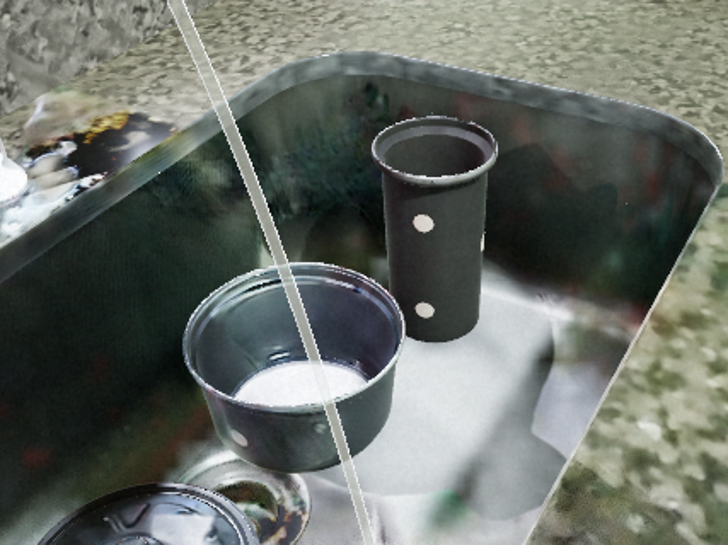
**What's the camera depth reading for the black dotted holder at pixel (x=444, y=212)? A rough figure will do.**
roughly 59 cm

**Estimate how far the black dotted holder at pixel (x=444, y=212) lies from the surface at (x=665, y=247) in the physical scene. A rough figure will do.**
roughly 15 cm

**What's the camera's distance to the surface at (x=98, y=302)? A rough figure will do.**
roughly 56 cm

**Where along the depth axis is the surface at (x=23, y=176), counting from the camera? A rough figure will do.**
roughly 53 cm

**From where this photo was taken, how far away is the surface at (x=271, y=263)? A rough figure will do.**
roughly 71 cm

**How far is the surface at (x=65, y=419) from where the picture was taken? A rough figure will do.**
roughly 56 cm

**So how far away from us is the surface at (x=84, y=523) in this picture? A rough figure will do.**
roughly 54 cm

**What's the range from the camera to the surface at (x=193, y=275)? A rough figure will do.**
roughly 63 cm

